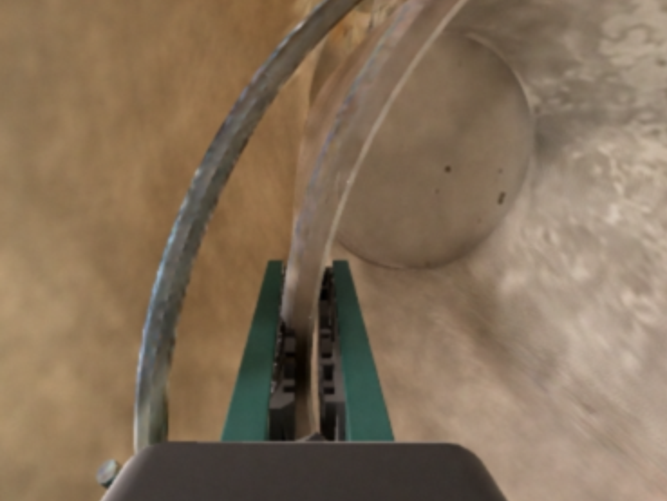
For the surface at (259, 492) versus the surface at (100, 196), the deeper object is the surface at (100, 196).
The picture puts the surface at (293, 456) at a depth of 1.1 inches.
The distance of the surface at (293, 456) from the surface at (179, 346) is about 5.3 inches.
